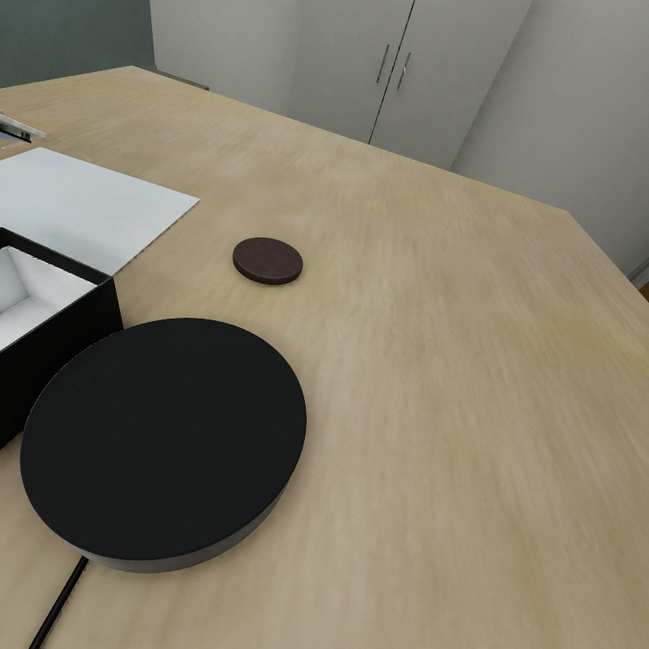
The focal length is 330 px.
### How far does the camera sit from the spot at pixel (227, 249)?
~37.4 cm.

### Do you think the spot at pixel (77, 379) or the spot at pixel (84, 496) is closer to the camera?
The spot at pixel (84, 496).

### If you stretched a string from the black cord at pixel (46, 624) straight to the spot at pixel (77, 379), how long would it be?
~11.2 cm.

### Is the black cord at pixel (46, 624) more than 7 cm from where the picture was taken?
Yep.

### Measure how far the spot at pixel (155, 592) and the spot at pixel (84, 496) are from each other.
~6.1 cm.

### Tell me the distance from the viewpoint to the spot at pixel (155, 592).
~16.5 cm.

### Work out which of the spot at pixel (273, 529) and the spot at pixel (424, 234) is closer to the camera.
The spot at pixel (273, 529).

